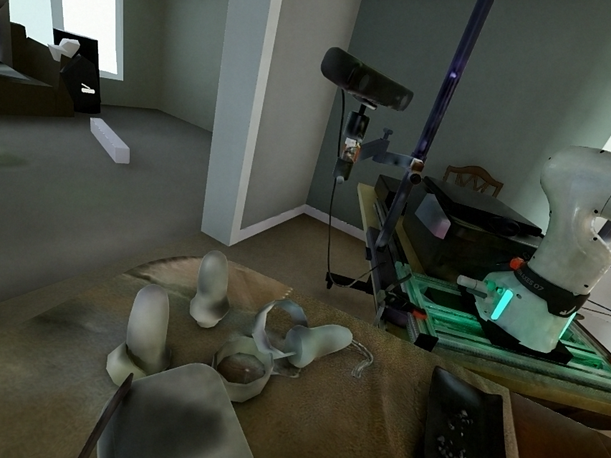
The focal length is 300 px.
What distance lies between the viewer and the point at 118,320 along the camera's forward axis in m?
0.429

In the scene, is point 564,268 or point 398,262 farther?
point 398,262

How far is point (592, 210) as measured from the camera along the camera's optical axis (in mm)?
501

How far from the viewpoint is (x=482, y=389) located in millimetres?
475

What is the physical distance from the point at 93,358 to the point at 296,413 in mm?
254

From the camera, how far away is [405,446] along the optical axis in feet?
1.194

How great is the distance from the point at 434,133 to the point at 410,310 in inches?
16.96

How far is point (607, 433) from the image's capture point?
1.414 metres

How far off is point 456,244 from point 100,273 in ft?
5.473

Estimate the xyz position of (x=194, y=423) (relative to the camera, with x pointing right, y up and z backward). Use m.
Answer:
(-0.089, -0.159, -0.249)

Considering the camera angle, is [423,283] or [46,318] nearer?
[46,318]

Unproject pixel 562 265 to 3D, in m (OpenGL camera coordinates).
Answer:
(0.483, -0.068, -0.527)

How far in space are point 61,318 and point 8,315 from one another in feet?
4.024

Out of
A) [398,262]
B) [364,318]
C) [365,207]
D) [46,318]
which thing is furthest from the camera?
[364,318]

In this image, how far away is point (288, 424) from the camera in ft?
1.167

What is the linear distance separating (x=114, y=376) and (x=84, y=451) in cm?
14.8

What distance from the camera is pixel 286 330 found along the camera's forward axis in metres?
0.486

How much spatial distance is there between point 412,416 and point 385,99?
425mm

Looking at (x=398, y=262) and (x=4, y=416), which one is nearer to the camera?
(x=4, y=416)

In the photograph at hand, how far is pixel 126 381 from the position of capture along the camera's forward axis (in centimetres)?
25.3

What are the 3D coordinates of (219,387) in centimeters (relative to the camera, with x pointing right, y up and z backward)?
(-8.0, -15.0, -28.7)

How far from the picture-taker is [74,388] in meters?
0.339

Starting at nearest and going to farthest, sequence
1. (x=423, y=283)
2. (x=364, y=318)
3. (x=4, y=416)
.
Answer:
1. (x=4, y=416)
2. (x=423, y=283)
3. (x=364, y=318)
